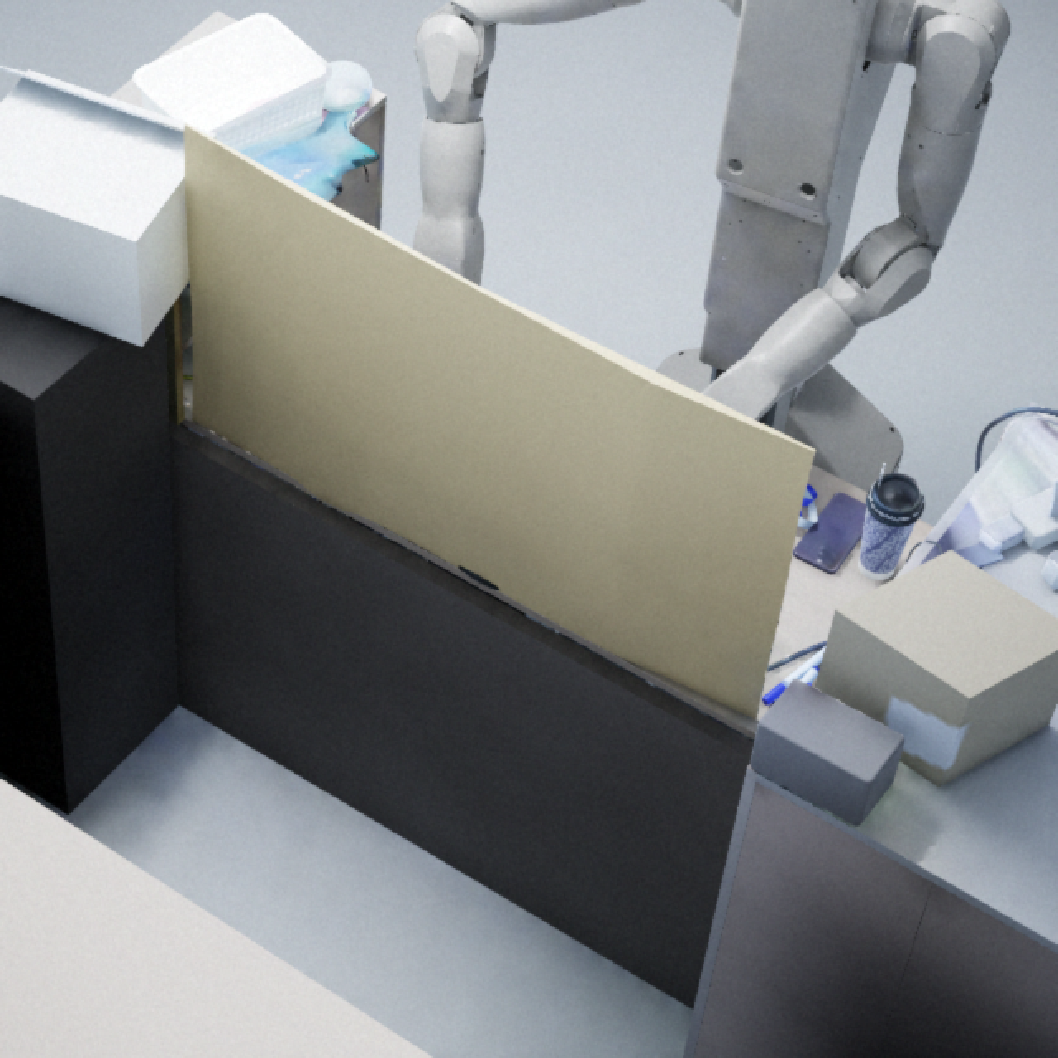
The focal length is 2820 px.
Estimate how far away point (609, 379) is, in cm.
385.4
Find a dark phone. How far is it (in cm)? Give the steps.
Pixel: (842, 538)
Edges: (816, 521), (854, 548)
Size in the image = √((854 − 816)² + (548 − 521)²) = 47 px
Physical size ≈ 7.8 cm
Distance = focal length × physical size / size in the image = 2820 × 7.8 / 47 = 468.0 cm
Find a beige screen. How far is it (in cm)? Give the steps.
Pixel: (470, 453)
Edges: (190, 279), (785, 588)
Size in the image = √((785 − 190)² + (588 − 279)²) = 670 px
Physical size ≈ 104.9 cm
Distance = focal length × physical size / size in the image = 2820 × 104.9 / 670 = 441.5 cm
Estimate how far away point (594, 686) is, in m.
4.359
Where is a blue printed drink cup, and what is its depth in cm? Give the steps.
Pixel: (876, 543)
Edges: (861, 541), (901, 553)
Size in the image = √((901 − 861)² + (553 − 541)²) = 42 px
Physical size ≈ 6.5 cm
Distance = focal length × physical size / size in the image = 2820 × 6.5 / 42 = 436.4 cm
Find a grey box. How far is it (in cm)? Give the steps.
Pixel: (819, 764)
Edges: (762, 716), (890, 786)
Size in the image = √((890 − 762)² + (786 − 716)²) = 146 px
Physical size ≈ 20.0 cm
Distance = focal length × physical size / size in the image = 2820 × 20.0 / 146 = 386.3 cm
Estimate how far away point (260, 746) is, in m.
5.058
